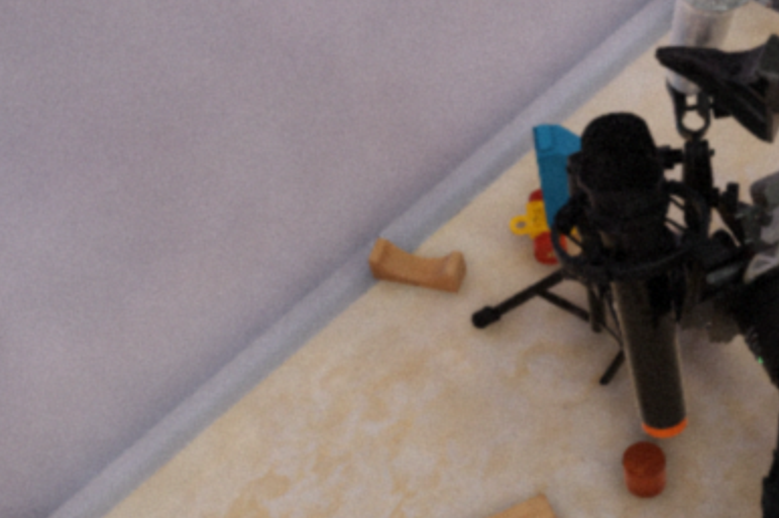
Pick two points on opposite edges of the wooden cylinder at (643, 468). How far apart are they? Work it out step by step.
True size ~ 4.0 cm
Edge pixels: (643, 441), (643, 497)
Apparent size = 497 - 441 = 56 px
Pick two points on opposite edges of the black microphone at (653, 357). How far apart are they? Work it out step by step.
True size ~ 3.4 cm
Edge pixels: (628, 362), (679, 352)
Apparent size = sqrt((679 - 628)**2 + (362 - 352)**2) = 52 px
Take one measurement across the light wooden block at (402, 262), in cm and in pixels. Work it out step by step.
True size ~ 8.1 cm
Edge pixels: (369, 257), (465, 273)
Apparent size = sqrt((465 - 369)**2 + (273 - 257)**2) = 97 px
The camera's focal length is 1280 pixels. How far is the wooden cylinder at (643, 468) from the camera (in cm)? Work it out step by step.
Depth = focal length * true size / apparent size = 1280 * 4.0 / 56 = 91.4 cm
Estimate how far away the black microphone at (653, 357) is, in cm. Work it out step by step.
Depth = focal length * true size / apparent size = 1280 * 3.4 / 52 = 83.7 cm
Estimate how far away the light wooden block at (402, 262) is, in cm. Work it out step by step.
Depth = focal length * true size / apparent size = 1280 * 8.1 / 97 = 106.9 cm
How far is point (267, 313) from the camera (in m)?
1.06
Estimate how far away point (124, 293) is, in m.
0.93
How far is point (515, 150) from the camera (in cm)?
114.4
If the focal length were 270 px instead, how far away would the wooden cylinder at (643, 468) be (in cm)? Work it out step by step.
Depth = focal length * true size / apparent size = 270 * 4.0 / 56 = 19.3 cm
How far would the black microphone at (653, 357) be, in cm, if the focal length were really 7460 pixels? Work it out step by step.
Depth = focal length * true size / apparent size = 7460 * 3.4 / 52 = 487.8 cm
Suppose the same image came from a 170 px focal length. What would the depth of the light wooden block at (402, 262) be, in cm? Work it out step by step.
Depth = focal length * true size / apparent size = 170 * 8.1 / 97 = 14.2 cm
